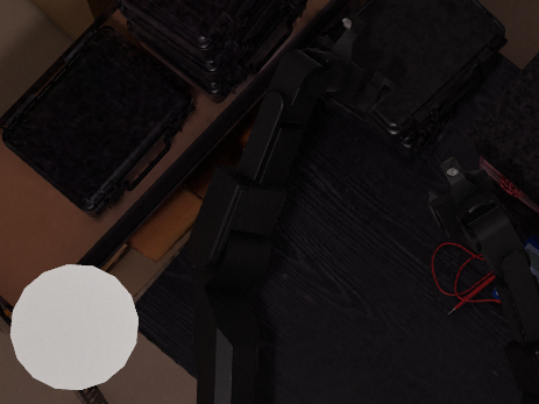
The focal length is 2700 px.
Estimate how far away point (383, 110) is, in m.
4.51
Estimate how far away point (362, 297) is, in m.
4.68
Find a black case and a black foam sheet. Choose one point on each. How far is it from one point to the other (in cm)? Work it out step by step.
Black case: pixel (106, 99), depth ~ 457.4 cm
Black foam sheet: pixel (537, 123), depth ~ 458.1 cm
Difference in the image plane ~ 73.1 cm
Depth difference = 458.1 - 457.4 = 0.7 cm
Straight-line distance = sqrt(difference in the image plane**2 + depth difference**2) = sqrt(73.1**2 + 0.7**2) = 73.1 cm
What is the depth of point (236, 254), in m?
4.33
